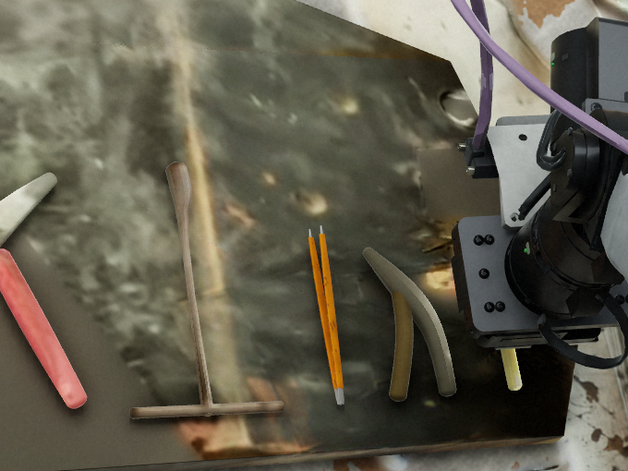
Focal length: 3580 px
Prompt: what depth is the orange tweezers @ 332,347 at
(1) 15.4 ft
(2) 10.0 ft
(3) 4.3 ft
(4) 6.5 ft
Response: (4)

Prompt: What's the depth to the red handled pliers @ 2,265?
(1) 6.4 ft
(2) 11.9 ft
Response: (1)

Prompt: Length of the straight line joining the olive-brown pliers @ 426,320 and the orange tweezers @ 332,347?
(1) 0.3 ft
(2) 0.1 ft
(3) 0.2 ft
Response: (3)

Prompt: Please tell me the depth of pixel 363,456 as seen from the camera.
(1) 14.3 ft
(2) 6.6 ft
Response: (2)

Prompt: Work out how far pixel 194,11 is from the camera's viewpoint.
(1) 2.0 ft
(2) 3.6 ft
(3) 6.7 ft
Response: (3)

